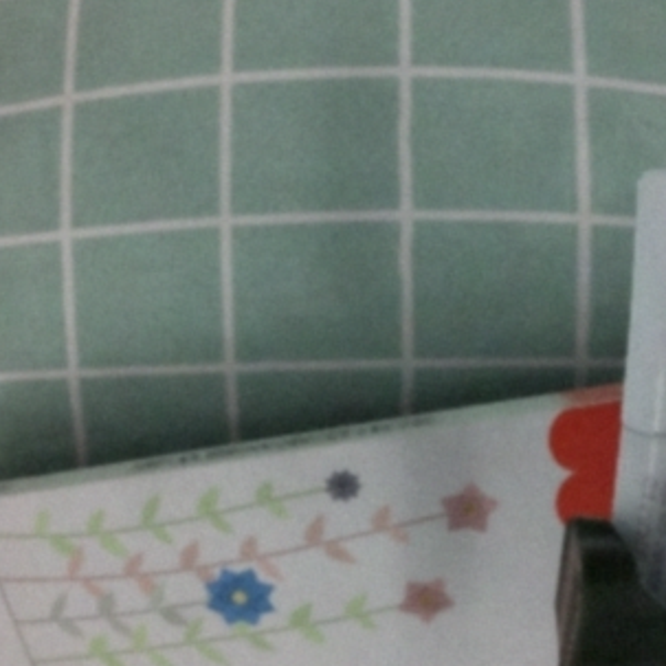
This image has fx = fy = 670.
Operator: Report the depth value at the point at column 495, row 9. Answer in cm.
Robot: Estimated at 16.7 cm.
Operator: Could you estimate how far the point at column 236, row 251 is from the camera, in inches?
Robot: Roughly 7.0 in from the viewpoint.
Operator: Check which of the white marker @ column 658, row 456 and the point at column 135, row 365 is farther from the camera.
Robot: the point at column 135, row 365
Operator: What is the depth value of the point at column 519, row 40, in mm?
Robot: It's about 167 mm away.
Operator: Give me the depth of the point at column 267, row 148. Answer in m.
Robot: It's 0.174 m away.
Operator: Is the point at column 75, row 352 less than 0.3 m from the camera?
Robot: Yes.
